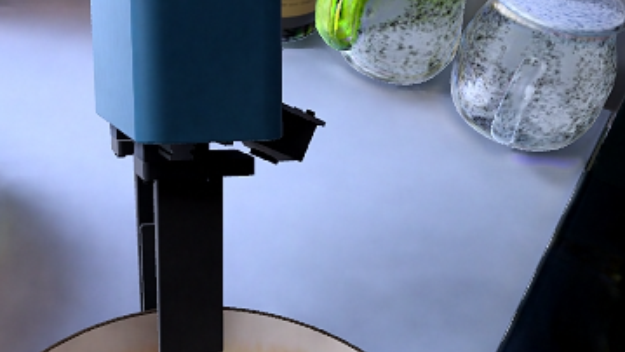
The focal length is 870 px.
depth gap the point at x=575, y=46 vs the point at x=171, y=157 - 24.5 cm
farther from camera (the glass jar at x=510, y=81 vs the point at x=181, y=175) - The glass jar at x=510, y=81
which farther the point at x=187, y=138 or the point at x=509, y=101 - The point at x=509, y=101
larger camera distance the point at x=587, y=107 or the point at x=133, y=324 - The point at x=587, y=107
the point at x=171, y=157 distance from the glass jar at x=510, y=81 - 30.5 cm
d(the point at x=587, y=107, the point at x=509, y=101) - 6.0 cm
